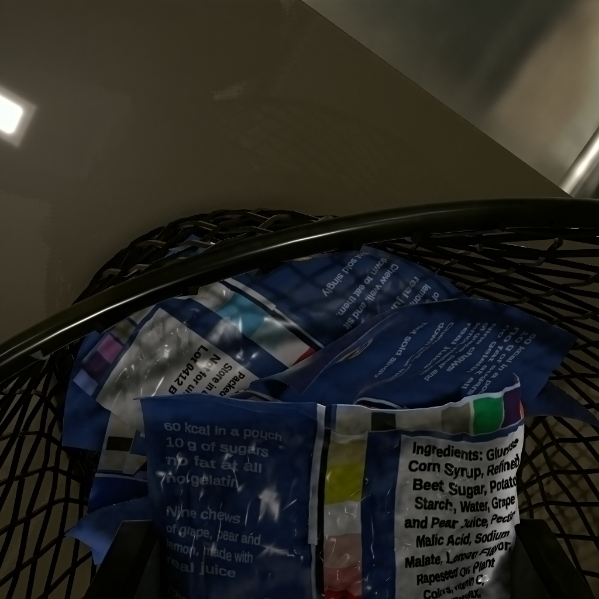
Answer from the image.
<question>0.12 m — is the point at x=127, y=165 closer than that to the camera? Write 1 for yes and 0 for no.</question>
<answer>0</answer>
<question>How much greater is the camera distance to the point at x=75, y=510 than to the point at x=415, y=544?</question>
<answer>0.080 m.</answer>
<question>In terms of depth, which comes first from the camera: the point at x=261, y=26 or the black basket at pixel x=168, y=282?</question>
<answer>The black basket at pixel x=168, y=282.</answer>
<question>Is the gap between the camera and the point at x=264, y=123 smaller than 0.3 m? Write 1 for yes and 0 for no.</question>
<answer>1</answer>
